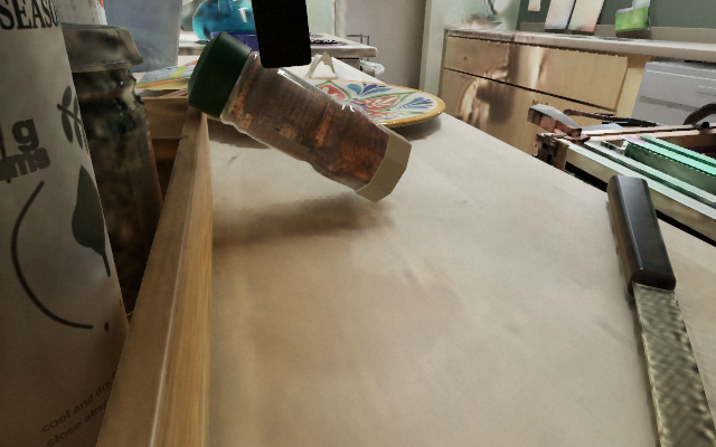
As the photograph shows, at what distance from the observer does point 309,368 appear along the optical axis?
0.141 meters

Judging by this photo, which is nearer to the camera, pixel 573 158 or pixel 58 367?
pixel 58 367

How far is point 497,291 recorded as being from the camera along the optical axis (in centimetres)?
18.4

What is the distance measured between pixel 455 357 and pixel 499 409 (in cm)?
2.3

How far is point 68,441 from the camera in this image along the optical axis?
0.306 feet

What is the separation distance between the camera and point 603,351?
0.502 feet

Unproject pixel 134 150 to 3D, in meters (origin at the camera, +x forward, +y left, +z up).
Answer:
(0.133, 0.065, 0.021)

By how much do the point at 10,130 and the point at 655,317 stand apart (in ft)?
0.608

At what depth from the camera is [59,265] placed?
3.28 inches

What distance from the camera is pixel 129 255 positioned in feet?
0.453

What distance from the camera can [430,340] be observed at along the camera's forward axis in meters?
0.155

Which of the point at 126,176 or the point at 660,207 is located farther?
the point at 660,207

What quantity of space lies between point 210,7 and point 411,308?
1.254m

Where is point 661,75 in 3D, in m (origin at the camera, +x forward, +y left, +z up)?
(1.615, -1.082, 0.528)

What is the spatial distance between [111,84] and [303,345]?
0.317ft

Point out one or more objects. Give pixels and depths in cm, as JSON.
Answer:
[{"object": "slotted spoon", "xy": [644, 275], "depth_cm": 17.5}, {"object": "container", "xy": [270, 97], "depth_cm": 22.0}]

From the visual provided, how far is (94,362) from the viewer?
0.311 feet

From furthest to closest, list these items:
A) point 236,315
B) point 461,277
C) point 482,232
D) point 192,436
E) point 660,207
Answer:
point 660,207
point 482,232
point 461,277
point 236,315
point 192,436
